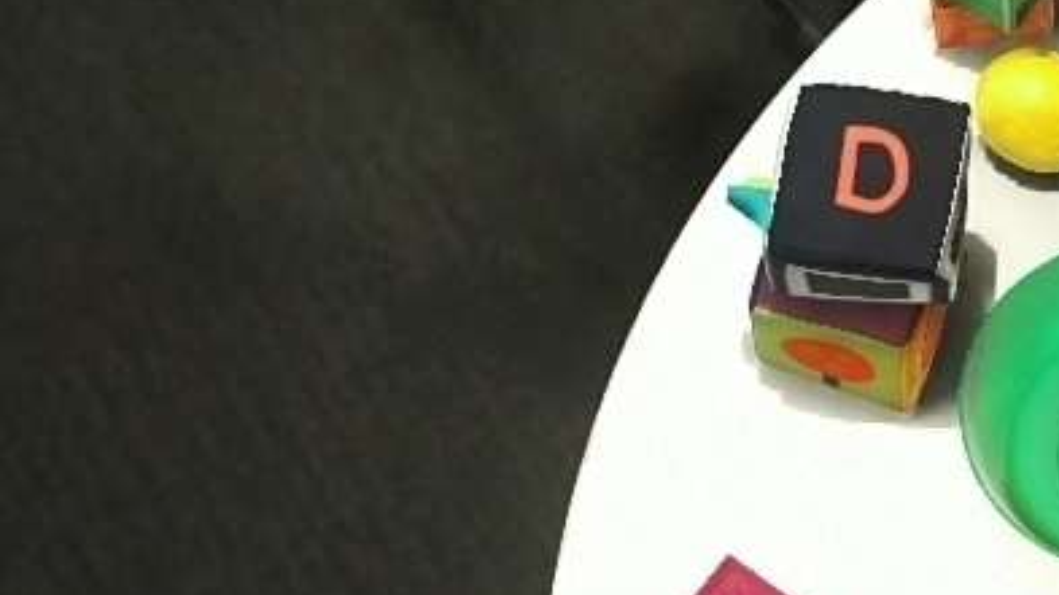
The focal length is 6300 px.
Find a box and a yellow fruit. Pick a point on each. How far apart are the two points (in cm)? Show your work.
Box: pixel (833, 197), depth ~ 270.3 cm
Yellow fruit: pixel (1025, 122), depth ~ 283.0 cm
Offset in the image plane ~ 9.1 cm
Depth offset = 283.0 - 270.3 = 12.7 cm
Distance = sqrt(offset in the image plane**2 + depth offset**2) = sqrt(9.1**2 + 12.7**2) = 15.6 cm
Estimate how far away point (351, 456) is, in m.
3.607
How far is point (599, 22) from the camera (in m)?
3.695
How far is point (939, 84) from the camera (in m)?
2.889
